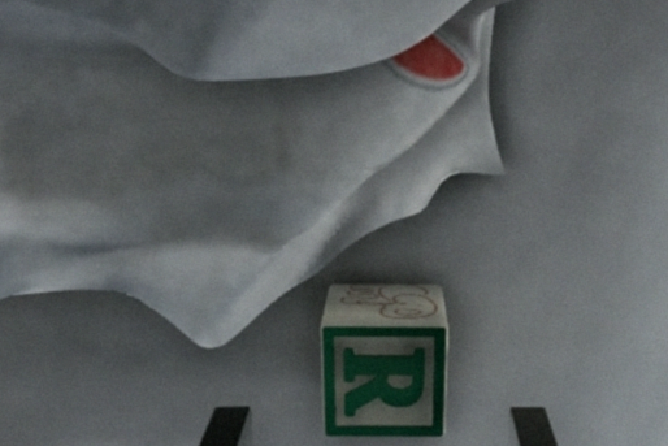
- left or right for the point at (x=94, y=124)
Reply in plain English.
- The point at (x=94, y=124)? left.
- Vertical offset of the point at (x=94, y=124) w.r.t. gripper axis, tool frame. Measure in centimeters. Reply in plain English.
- About 6.3cm up.
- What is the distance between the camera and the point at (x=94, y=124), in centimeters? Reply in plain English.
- Roughly 17.7cm from the viewpoint.
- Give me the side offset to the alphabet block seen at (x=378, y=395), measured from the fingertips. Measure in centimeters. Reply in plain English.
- 0.1cm left or so.
